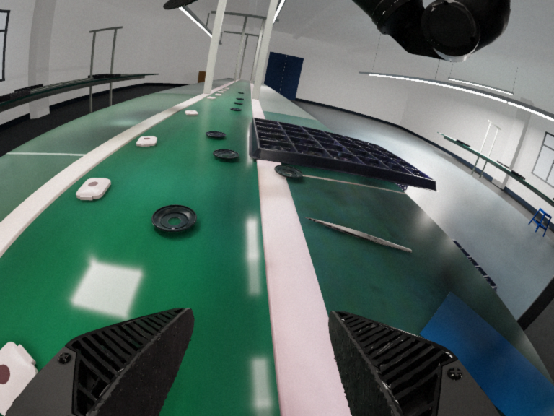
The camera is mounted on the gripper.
the black parts tray at pixel [266, 147] distance from the silver metal tweezers at pixel [365, 236]: 10.8 inches
est. distance the surface at [276, 356] to the surface at [351, 159]: 17.5 inches
the surface at [307, 280] or the silver metal tweezers at pixel [365, 236] in front: The surface at [307, 280]
